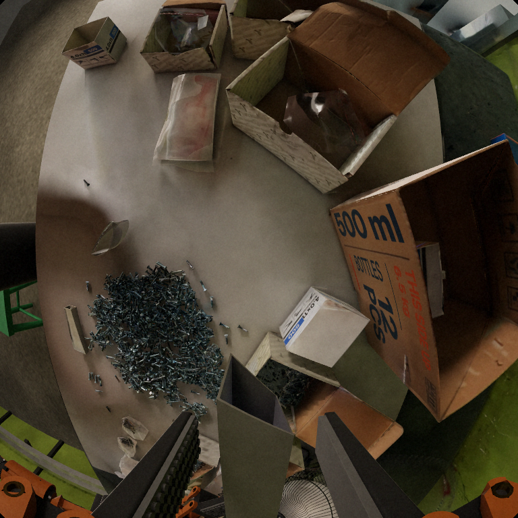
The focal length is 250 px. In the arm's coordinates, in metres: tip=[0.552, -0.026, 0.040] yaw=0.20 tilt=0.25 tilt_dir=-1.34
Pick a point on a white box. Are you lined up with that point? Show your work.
White box: pixel (324, 322)
Going straight down, the gripper lands at: (257, 390)
Gap right in the picture ≈ 0.094 m
Gap up in the picture ≈ -0.046 m (as if seen from straight overhead; perspective puts the point's pixel above the landing spot)
Picture right, in the arm's axes = (cos(yaw), sin(yaw)) = (cos(0.20), sin(0.20)) = (0.980, 0.199)
Picture up, in the arm's axes = (-sin(yaw), cos(yaw)) = (-0.199, 0.980)
Move = gap right * picture right + gap up * picture up = 0.094 * (0.980, 0.199) + (-0.046) * (-0.199, 0.980) = (0.101, -0.026) m
New position = tip + move = (0.552, -0.026) + (0.101, -0.026) = (0.653, -0.052) m
Length of the move = sqrt(0.101^2 + (-0.026)^2) = 0.104 m
Lined up (within 0.02 m)? 0.104 >= 0.02, so no
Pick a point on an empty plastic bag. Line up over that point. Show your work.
Empty plastic bag: pixel (318, 123)
Going straight down, the gripper lands at: (257, 390)
Gap right in the picture ≈ 0.092 m
Gap up in the picture ≈ 0.244 m
Picture right, in the arm's axes = (cos(yaw), sin(yaw)) = (cos(0.20), sin(0.20)) = (0.980, 0.199)
Picture up, in the arm's axes = (-sin(yaw), cos(yaw)) = (-0.199, 0.980)
Move = gap right * picture right + gap up * picture up = 0.092 * (0.980, 0.199) + 0.244 * (-0.199, 0.980) = (0.042, 0.257) m
New position = tip + move = (0.552, -0.026) + (0.042, 0.257) = (0.594, 0.231) m
Length of the move = sqrt(0.042^2 + 0.257^2) = 0.260 m
Lined up before moving (within 0.02 m)? 0.260 >= 0.02, so no
